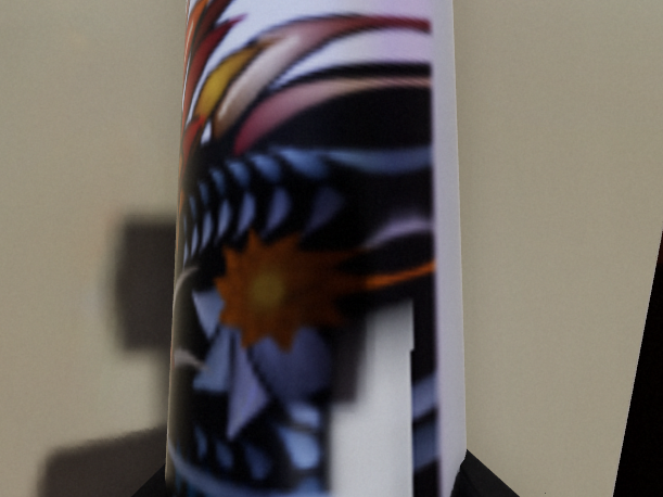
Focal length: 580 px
Query: Which one is closer up, the spot at pixel (594,112) or the spot at pixel (228,164)? Answer in a sentence.
Result: It looks like the spot at pixel (228,164) is nearer.
Query: distance from camera to the spot at pixel (657,15)? Tell me briefly.
Result: Maybe 5.9 inches.
Query: Under 10 inches from the camera, the spot at pixel (628,301)?
Result: yep
